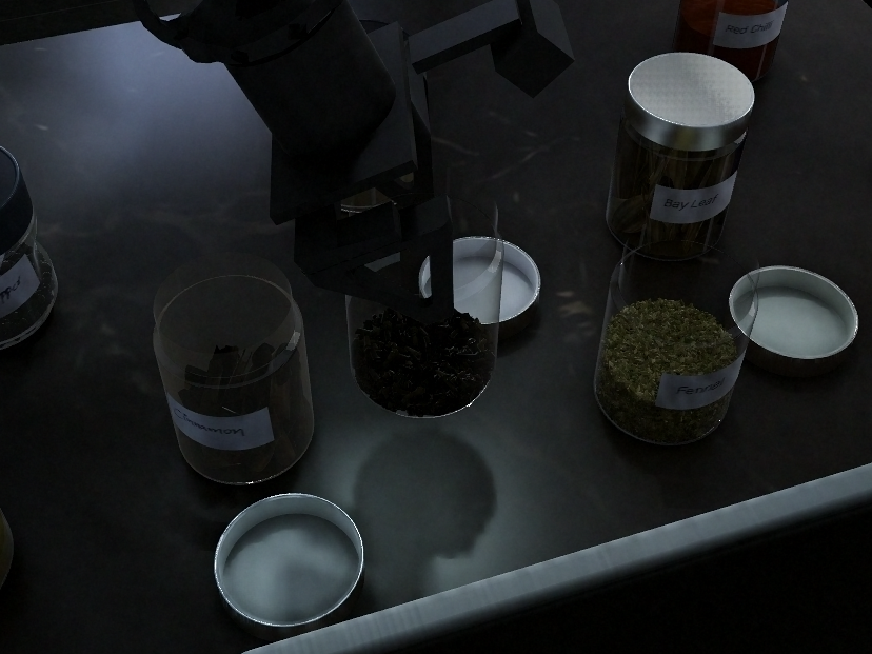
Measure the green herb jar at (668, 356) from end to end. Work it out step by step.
True span ≈ 13.1 cm
Edge pixels: (647, 442), (703, 219)
Apparent span = sqrt((703 - 647)^2 + (442 - 219)^2) = 230 px
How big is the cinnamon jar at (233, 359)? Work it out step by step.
True span ≈ 13.0 cm
Edge pixels: (208, 255), (264, 481)
Apparent span = sqrt((264 - 208)^2 + (481 - 255)^2) = 233 px
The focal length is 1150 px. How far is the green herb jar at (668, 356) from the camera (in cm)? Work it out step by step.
Distance = focal length * true span / apparent span = 1150 * 13.1 / 230 = 65.5 cm
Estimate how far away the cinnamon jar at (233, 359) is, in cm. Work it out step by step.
Distance = focal length * true span / apparent span = 1150 * 13.0 / 233 = 64.2 cm
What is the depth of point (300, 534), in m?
0.619
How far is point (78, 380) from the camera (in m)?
0.700
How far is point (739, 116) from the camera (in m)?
0.688
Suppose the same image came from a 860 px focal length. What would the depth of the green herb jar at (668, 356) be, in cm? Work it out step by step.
Distance = focal length * true span / apparent span = 860 * 13.1 / 230 = 49.0 cm
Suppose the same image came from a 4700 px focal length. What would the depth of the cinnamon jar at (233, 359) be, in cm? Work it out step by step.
Distance = focal length * true span / apparent span = 4700 * 13.0 / 233 = 262.2 cm
